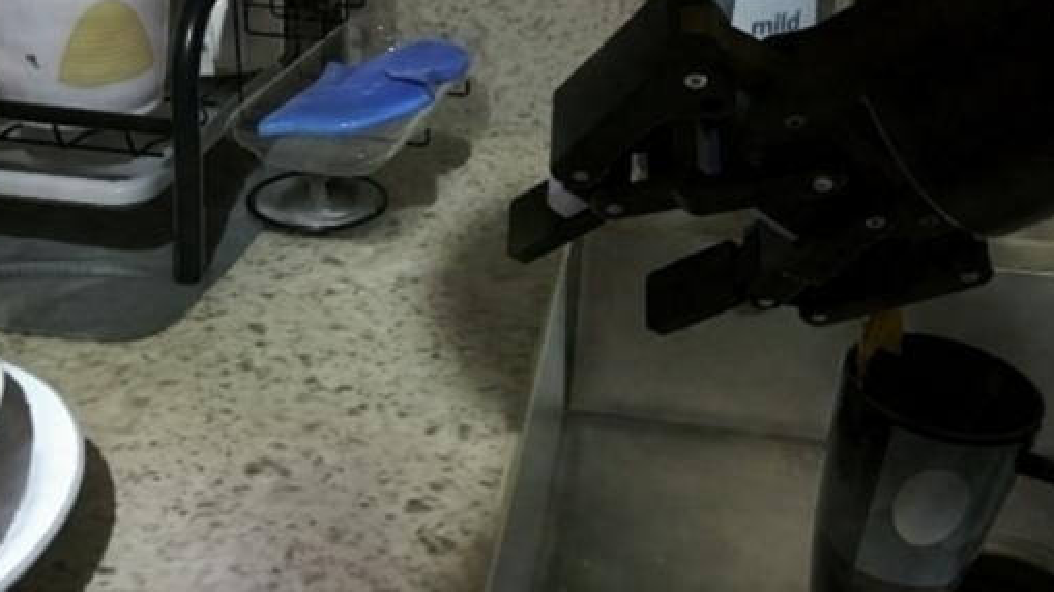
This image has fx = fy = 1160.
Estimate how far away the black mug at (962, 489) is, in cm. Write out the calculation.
Real size: about 11.1 cm
Edge pixels: (962, 342), (962, 581)
Apparent size = 581 - 342 = 239 px
Distance from the camera = focal length * real size / apparent size = 1160 * 11.1 / 239 = 53.9 cm
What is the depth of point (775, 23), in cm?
66.9
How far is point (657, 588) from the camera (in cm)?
62.3
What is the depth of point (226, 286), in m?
0.588
